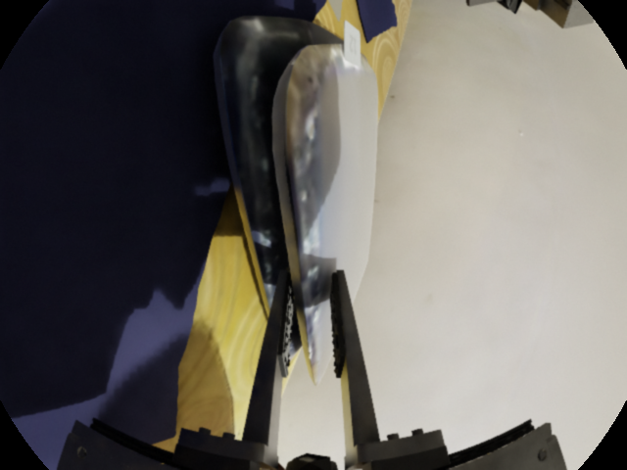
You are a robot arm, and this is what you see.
Operator: From where this photo was taken, how far away is the spot at pixel [150, 329], in centimeters? Just the number.
Robot: 9.2
Operator: What's the depth to the spot at pixel [133, 201], in centimeters? Just the number.
Robot: 7.5
Operator: How far is the spot at pixel [357, 186] from me, looking through this camera, in centimeters? Just the number.
Robot: 15.1
Operator: Depth of the spot at pixel [247, 173] from the viewer, in centimeters? Just the number.
Robot: 9.7
Operator: So how far is the spot at pixel [357, 186] from the spot at pixel [247, 173], in centimeters? Just the number.
Robot: 7.7
